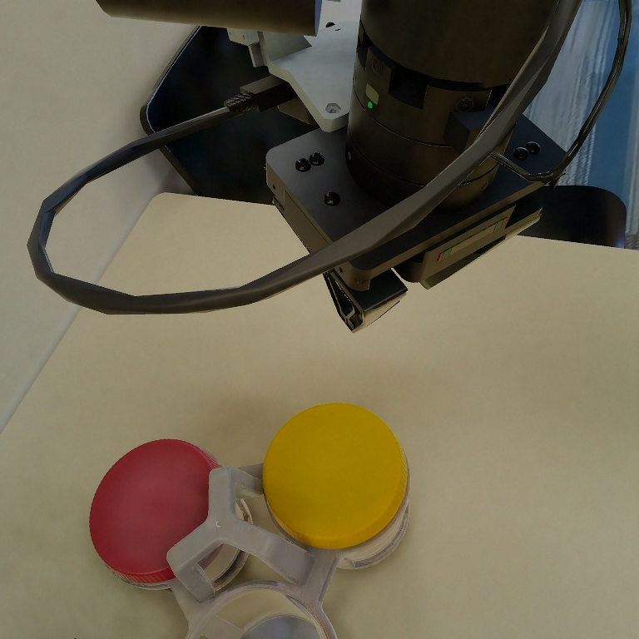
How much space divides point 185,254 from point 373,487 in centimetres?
36.7

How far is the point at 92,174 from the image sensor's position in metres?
0.23

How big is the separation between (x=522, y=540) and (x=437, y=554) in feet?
0.19

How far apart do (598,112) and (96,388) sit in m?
0.51

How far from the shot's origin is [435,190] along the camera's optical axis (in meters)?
0.12

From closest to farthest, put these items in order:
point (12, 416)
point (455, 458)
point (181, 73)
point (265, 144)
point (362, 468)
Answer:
1. point (362, 468)
2. point (455, 458)
3. point (12, 416)
4. point (181, 73)
5. point (265, 144)

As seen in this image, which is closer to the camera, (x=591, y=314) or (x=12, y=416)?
(x=591, y=314)

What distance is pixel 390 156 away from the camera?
0.658 ft

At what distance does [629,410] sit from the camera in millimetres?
460

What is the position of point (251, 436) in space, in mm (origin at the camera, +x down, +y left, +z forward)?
(98, 57, 513)

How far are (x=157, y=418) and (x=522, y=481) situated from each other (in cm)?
30.6

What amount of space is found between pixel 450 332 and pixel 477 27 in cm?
39.0

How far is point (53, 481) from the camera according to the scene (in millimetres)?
528

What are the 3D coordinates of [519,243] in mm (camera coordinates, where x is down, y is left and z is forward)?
(-70, -185, 567)

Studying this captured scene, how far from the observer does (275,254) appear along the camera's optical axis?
2.040 feet

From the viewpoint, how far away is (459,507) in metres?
0.45

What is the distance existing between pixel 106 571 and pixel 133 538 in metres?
0.11

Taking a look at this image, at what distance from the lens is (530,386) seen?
0.49 meters

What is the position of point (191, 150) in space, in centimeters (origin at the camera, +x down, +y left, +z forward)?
(-19.3, 14.6, 70.2)

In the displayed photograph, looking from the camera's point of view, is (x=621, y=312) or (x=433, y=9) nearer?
(x=433, y=9)

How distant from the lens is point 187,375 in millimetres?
561

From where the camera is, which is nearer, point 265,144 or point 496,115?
point 496,115

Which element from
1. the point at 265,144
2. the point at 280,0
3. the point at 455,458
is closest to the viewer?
the point at 280,0
